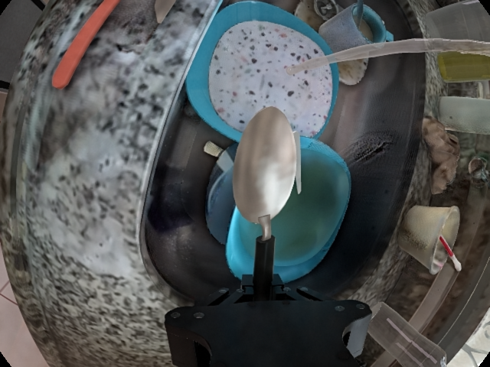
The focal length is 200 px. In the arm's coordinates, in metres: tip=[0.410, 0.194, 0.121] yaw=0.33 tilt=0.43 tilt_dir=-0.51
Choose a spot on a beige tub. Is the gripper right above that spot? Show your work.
Beige tub: at (432, 224)
Where the gripper would land: (229, 230)
Error right in the picture ≈ 0.243 m
Error up in the picture ≈ 0.007 m
Picture right, in the arm's axes = (cos(yaw), sin(yaw)) = (cos(0.33), sin(0.33)) = (0.946, 0.324)
Picture up, in the arm's axes = (-sin(yaw), cos(yaw)) = (-0.324, 0.946)
Move = error right × picture right + error up × picture up = 0.243 × (0.946, 0.324) + 0.007 × (-0.324, 0.946) = (0.228, 0.085) m
Goal = tip + move = (0.410, 0.194) + (0.228, 0.085) = (0.638, 0.279) m
Length of the move = √(0.228² + 0.085²) = 0.243 m
Lined up (within 0.02 m)? 0.243 ≥ 0.02, so no
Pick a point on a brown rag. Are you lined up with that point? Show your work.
Brown rag: at (442, 157)
Where the gripper would land: (229, 230)
Error right in the picture ≈ 0.328 m
Error up in the picture ≈ 0.095 m
Picture right, in the arm's axes = (cos(yaw), sin(yaw)) = (cos(0.33), sin(0.33)) = (0.946, 0.324)
Picture up, in the arm's axes = (-sin(yaw), cos(yaw)) = (-0.324, 0.946)
Move = error right × picture right + error up × picture up = 0.328 × (0.946, 0.324) + 0.095 × (-0.324, 0.946) = (0.280, 0.196) m
Goal = tip + move = (0.410, 0.194) + (0.280, 0.196) = (0.690, 0.390) m
Length of the move = √(0.280² + 0.196²) = 0.342 m
Lined up (within 0.02 m)? 0.342 ≥ 0.02, so no
